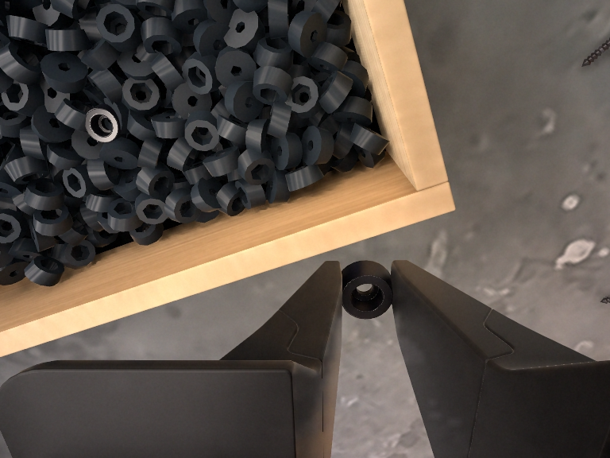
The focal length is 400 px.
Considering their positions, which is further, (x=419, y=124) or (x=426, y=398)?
(x=419, y=124)

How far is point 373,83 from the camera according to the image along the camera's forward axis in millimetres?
149

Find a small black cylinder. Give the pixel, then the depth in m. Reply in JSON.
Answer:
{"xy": [356, 308], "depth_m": 0.108}

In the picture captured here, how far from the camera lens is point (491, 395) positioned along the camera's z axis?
0.186 feet

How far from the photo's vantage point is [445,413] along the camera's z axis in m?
0.073

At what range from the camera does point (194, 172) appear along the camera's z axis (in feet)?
0.570

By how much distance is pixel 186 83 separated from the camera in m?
0.158

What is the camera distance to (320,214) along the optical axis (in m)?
0.145

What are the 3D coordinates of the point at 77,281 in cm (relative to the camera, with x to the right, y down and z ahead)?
(-10.3, 2.4, 18.2)

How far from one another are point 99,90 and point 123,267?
0.074 metres

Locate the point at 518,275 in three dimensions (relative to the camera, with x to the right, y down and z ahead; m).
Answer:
(0.126, 0.028, 0.237)

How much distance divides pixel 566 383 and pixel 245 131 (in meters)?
0.140

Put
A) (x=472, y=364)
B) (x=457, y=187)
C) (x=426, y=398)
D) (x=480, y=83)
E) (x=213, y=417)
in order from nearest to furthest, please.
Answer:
(x=213, y=417) → (x=472, y=364) → (x=426, y=398) → (x=480, y=83) → (x=457, y=187)

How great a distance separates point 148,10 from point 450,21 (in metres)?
0.133

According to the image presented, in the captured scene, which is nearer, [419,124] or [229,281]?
[419,124]

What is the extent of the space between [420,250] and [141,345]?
0.190 metres

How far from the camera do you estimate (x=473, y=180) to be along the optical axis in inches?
8.50

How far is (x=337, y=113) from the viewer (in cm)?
15.8
